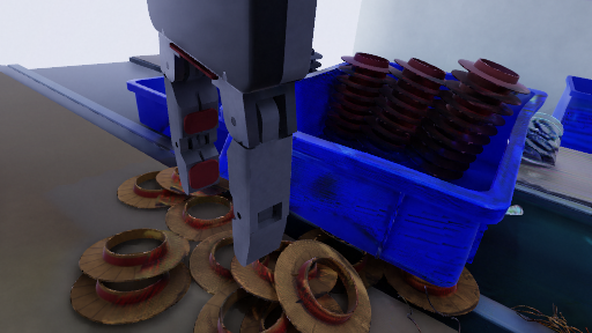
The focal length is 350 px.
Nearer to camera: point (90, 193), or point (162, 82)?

Point (90, 193).

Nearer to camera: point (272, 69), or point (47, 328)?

Point (272, 69).

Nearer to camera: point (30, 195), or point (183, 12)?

Point (183, 12).

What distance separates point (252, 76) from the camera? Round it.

7 inches.

